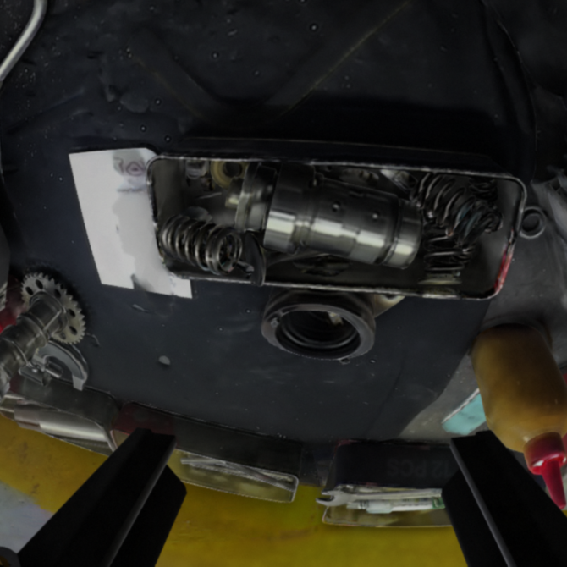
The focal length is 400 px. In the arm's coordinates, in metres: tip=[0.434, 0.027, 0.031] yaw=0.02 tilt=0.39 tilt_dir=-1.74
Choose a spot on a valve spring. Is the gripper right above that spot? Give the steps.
Valve spring: pixel (211, 228)
Spot straight below the gripper: (335, 249)
Gap right in the image ~ -0.054 m
Gap up in the image ~ 0.027 m
Image right, in the arm's axes = (cos(yaw), sin(yaw)) = (cos(0.02), sin(0.02)) = (1.000, 0.020)
Image up, in the arm's axes = (-sin(yaw), cos(yaw)) = (-0.020, 1.000)
Move = gap right * image right + gap up * image up = -0.054 * (1.000, 0.020) + 0.027 * (-0.020, 1.000) = (-0.055, 0.026) m
New position = tip + move = (0.434, 0.027) + (-0.055, 0.026) = (0.379, 0.053) m
Distance to move = sqrt((-0.055)**2 + 0.026**2) = 0.061 m
Lined up (within 0.02 m)? 0.061 >= 0.02, so no
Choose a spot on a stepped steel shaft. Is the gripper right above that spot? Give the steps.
Stepped steel shaft: pixel (300, 204)
Spot straight below the gripper: (335, 249)
Gap right in the image ~ -0.013 m
Gap up in the image ~ 0.040 m
Image right, in the arm's axes = (cos(yaw), sin(yaw)) = (cos(0.02), sin(0.02)) = (1.000, 0.020)
Image up, in the arm's axes = (-sin(yaw), cos(yaw)) = (-0.020, 1.000)
Move = gap right * image right + gap up * image up = -0.013 * (1.000, 0.020) + 0.040 * (-0.020, 1.000) = (-0.014, 0.040) m
New position = tip + move = (0.434, 0.027) + (-0.014, 0.040) = (0.420, 0.067) m
Distance to move = sqrt((-0.014)**2 + 0.040**2) = 0.042 m
Lined up (within 0.02 m)? 0.042 >= 0.02, so no
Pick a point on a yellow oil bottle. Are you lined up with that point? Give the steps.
Yellow oil bottle: pixel (540, 388)
Spot straight below the gripper: (335, 249)
Gap right in the image ~ 0.118 m
Gap up in the image ~ -0.055 m
Image right, in the arm's axes = (cos(yaw), sin(yaw)) = (cos(0.02), sin(0.02)) = (1.000, 0.020)
Image up, in the arm's axes = (-sin(yaw), cos(yaw)) = (-0.020, 1.000)
Move = gap right * image right + gap up * image up = 0.118 * (1.000, 0.020) + (-0.055) * (-0.020, 1.000) = (0.119, -0.053) m
New position = tip + move = (0.434, 0.027) + (0.119, -0.053) = (0.553, -0.026) m
Distance to move = sqrt(0.119**2 + (-0.053)**2) = 0.130 m
Lined up (within 0.02 m)? 0.130 >= 0.02, so no
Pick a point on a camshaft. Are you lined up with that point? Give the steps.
Camshaft: pixel (8, 357)
Spot straight below the gripper: (335, 249)
Gap right in the image ~ -0.207 m
Gap up in the image ~ -0.056 m
Image right, in the arm's axes = (cos(yaw), sin(yaw)) = (cos(0.02), sin(0.02)) = (1.000, 0.020)
Image up, in the arm's axes = (-sin(yaw), cos(yaw)) = (-0.020, 1.000)
Move = gap right * image right + gap up * image up = -0.207 * (1.000, 0.020) + (-0.056) * (-0.020, 1.000) = (-0.206, -0.060) m
New position = tip + move = (0.434, 0.027) + (-0.206, -0.060) = (0.228, -0.033) m
Distance to move = sqrt((-0.206)**2 + (-0.060)**2) = 0.215 m
Lined up (within 0.02 m)? 0.215 >= 0.02, so no
